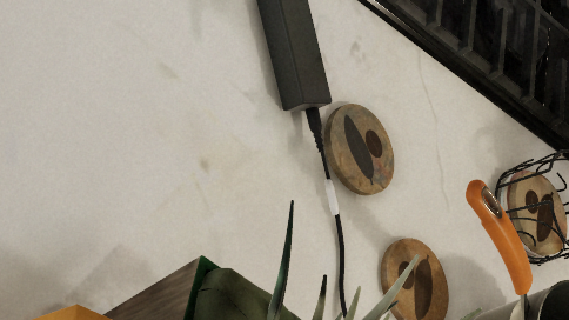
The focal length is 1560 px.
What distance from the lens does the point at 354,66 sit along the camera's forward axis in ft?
5.466

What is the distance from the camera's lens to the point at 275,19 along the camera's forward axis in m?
1.560

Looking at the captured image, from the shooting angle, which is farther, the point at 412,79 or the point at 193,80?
the point at 412,79

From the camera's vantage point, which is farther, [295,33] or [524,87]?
[524,87]

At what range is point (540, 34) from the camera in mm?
1945

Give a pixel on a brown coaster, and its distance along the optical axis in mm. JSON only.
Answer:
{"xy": [360, 159], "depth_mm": 1614}

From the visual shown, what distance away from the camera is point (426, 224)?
1.680 metres

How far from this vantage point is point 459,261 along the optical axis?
170.4cm

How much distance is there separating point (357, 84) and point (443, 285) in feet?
0.761

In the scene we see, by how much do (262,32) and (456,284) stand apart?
35.5 cm

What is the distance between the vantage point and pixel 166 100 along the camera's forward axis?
1.450 meters

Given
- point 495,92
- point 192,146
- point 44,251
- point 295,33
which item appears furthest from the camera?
point 495,92

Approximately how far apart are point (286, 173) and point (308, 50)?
0.129 metres

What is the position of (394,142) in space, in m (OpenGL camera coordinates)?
(0.118, 0.018, -1.679)

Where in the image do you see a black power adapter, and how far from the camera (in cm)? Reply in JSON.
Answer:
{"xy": [305, 71], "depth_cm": 155.6}

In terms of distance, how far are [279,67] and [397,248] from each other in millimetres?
229

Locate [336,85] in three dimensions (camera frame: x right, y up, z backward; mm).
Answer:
(55, 78, -1636)

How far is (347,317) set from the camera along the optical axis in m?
1.077

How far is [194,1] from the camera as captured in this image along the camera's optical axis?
1514 mm
